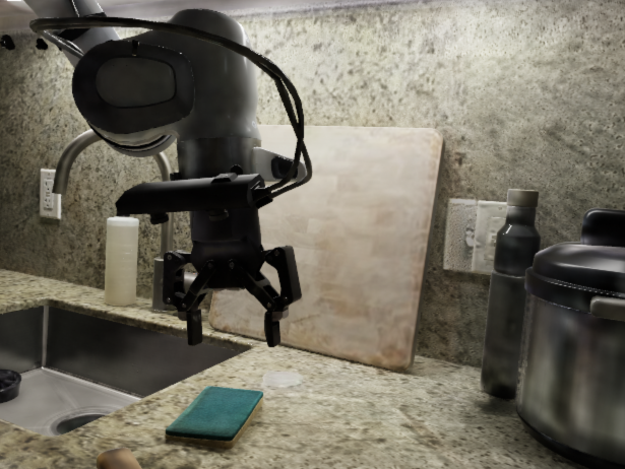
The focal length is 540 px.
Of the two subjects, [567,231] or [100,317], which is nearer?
[567,231]

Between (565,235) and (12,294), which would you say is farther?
(12,294)

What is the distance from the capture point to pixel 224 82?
0.53 metres

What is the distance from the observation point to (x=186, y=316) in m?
0.59

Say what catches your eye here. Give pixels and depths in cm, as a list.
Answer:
- faucet spout (61, 182): 98.1 cm
- teal sponge (229, 422): 58.8 cm
- soap bottle (120, 275): 109.7 cm

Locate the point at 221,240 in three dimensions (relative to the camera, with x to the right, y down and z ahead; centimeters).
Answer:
(-9.1, 0.6, 54.3)

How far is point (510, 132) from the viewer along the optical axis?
2.719 ft

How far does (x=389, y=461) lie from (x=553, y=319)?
235 mm

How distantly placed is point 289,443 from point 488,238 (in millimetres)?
451

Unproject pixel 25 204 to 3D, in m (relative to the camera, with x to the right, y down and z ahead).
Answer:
(-0.702, -0.074, 1.339)

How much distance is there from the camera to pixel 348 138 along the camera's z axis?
3.009 ft

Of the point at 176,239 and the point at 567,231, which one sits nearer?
the point at 567,231

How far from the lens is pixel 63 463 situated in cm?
51.6

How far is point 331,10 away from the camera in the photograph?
0.95 m

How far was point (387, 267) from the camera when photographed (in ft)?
2.79

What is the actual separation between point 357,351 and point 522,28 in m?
0.55

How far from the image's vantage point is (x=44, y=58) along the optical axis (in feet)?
4.21

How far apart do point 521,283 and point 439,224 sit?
194 mm
